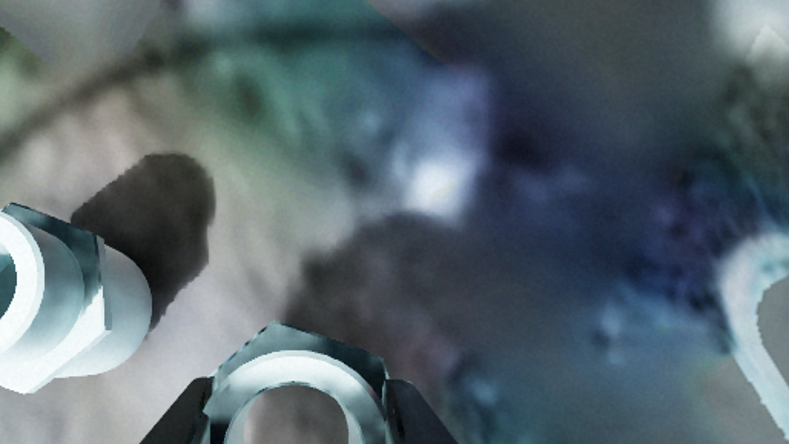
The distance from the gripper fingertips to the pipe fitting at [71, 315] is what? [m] I'd put it at 0.05 m.
